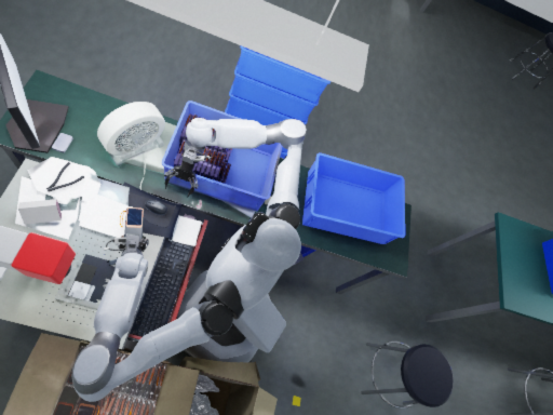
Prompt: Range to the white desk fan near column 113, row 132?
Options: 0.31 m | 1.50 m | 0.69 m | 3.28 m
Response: 1.50 m

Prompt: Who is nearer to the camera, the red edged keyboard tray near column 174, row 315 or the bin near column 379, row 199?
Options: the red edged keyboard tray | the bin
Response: the red edged keyboard tray

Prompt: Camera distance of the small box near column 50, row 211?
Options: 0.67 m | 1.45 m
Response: 1.45 m

